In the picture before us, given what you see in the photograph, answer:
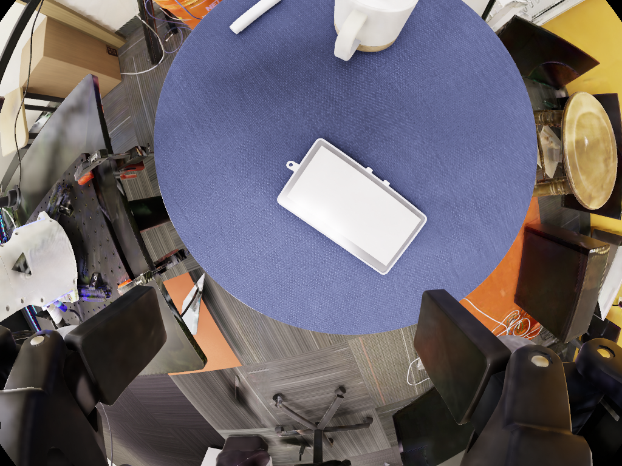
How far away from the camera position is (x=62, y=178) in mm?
324

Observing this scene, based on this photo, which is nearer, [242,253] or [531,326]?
[242,253]

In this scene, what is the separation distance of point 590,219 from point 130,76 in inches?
106.34

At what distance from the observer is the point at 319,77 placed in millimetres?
295

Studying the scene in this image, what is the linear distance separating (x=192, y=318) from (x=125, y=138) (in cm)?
102.5

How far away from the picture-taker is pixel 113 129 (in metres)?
1.033

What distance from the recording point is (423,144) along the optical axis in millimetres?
307

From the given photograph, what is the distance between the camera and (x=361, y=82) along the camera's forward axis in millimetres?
294

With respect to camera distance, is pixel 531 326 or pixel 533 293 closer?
pixel 533 293

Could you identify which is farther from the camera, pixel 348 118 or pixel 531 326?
pixel 531 326

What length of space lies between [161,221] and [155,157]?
0.832 feet

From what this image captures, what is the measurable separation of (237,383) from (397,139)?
1.555 meters

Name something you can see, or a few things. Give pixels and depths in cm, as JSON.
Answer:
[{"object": "stool", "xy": [594, 179], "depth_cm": 40.9}, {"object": "office chair", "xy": [319, 437], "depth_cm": 117.7}, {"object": "plastic case", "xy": [321, 192], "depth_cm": 30.5}, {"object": "white marker", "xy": [240, 24], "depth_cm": 26.6}]

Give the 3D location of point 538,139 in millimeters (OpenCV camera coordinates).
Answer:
(963, -397, 746)

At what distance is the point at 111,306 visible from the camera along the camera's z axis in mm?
55

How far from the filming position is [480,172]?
12.13 inches

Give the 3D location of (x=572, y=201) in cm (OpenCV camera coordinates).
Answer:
(120.2, -14.4, 75.0)

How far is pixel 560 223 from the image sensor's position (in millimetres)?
1000
